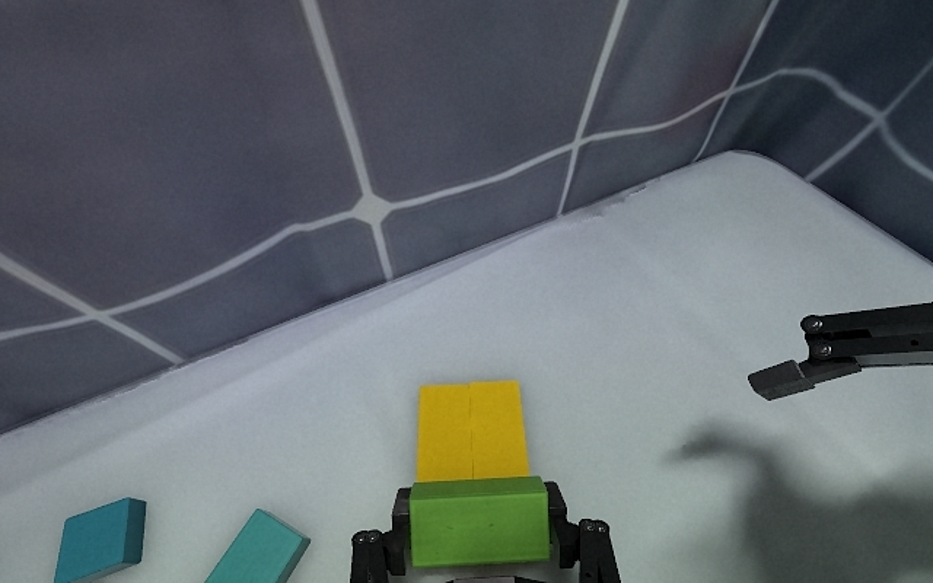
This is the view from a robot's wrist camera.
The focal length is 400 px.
Wrist camera view: which way, up or down, to aim the gripper at the small dark teal block at column 110, row 525? Answer in JSON.
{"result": "down"}
Along the gripper's pointing direction, would the orange long block at column 492, row 452 lie beyond a 0.7 inches advance? Answer in JSON.
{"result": true}
The small dark teal block at column 110, row 525 - right of the hand or not? Answer in JSON.
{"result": false}
What lateral and vertical jog brings the TCP onto the line toward the orange long block at column 492, row 452 (inches)? Answer in JSON. Count right and down as positive.
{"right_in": 0.4, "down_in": -0.1}
Let me know the depth of the small dark teal block at column 110, row 525. I need it in inches. Answer in JSON.
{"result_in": 7.9}
